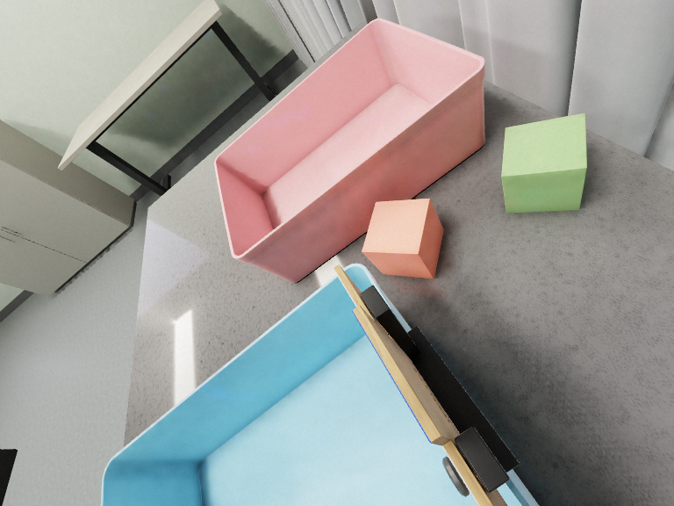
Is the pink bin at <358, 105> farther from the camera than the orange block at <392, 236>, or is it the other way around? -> The pink bin
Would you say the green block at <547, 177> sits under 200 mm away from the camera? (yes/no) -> No
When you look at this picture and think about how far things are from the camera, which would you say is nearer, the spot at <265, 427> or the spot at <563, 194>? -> The spot at <563, 194>
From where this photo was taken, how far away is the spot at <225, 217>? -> 395 mm
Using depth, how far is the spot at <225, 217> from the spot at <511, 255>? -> 336 mm
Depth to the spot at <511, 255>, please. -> 296 mm
